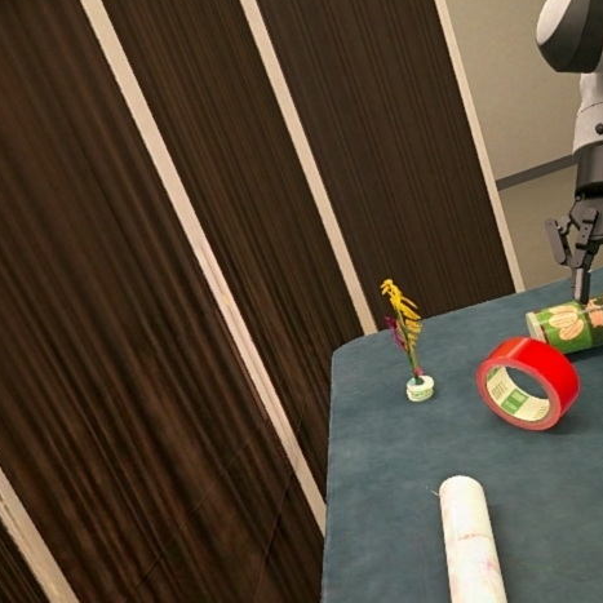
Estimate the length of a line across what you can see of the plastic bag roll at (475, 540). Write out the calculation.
Real span ~ 4.4 cm
Opposite edges: (445, 546), (492, 537)
Span in pixels = sqrt((492 - 445)**2 + (546 - 537)**2) = 48 px
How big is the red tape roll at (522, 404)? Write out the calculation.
Real span ~ 11.0 cm
Opposite edges: (500, 415), (556, 348)
Span in pixels = sqrt((556 - 500)**2 + (415 - 348)**2) = 87 px
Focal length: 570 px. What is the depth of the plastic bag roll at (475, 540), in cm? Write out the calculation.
Distance = focal length * real span / span in pixels = 570 * 4.4 / 48 = 52.2 cm
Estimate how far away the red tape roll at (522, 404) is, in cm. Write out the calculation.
Distance = focal length * real span / span in pixels = 570 * 11.0 / 87 = 72.1 cm
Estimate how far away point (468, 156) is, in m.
1.56
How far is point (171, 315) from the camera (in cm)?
97.4
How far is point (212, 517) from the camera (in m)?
1.04
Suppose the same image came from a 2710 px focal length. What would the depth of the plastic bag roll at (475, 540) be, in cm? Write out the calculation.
Distance = focal length * real span / span in pixels = 2710 * 4.4 / 48 = 248.4 cm
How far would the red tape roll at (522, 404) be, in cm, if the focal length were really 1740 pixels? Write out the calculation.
Distance = focal length * real span / span in pixels = 1740 * 11.0 / 87 = 220.0 cm
